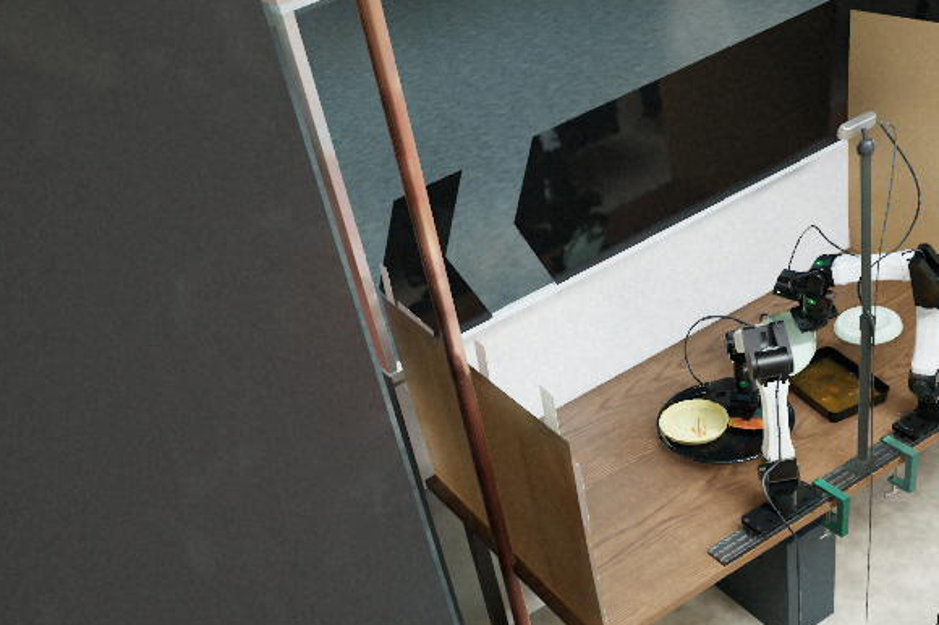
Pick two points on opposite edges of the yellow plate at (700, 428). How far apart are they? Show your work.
Real size ≈ 18.4 cm
Edge pixels: (659, 422), (728, 422)
Size in the image = 728 − 659 = 69 px
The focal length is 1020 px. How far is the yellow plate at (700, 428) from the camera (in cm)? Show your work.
Distance from the camera = focal length × real size / size in the image = 1020 × 18.4 / 69 = 272.0 cm
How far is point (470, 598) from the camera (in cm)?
322.0
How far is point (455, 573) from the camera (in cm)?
313.7
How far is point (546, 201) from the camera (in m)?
2.697
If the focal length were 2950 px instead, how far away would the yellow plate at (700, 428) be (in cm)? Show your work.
Distance from the camera = focal length × real size / size in the image = 2950 × 18.4 / 69 = 786.7 cm
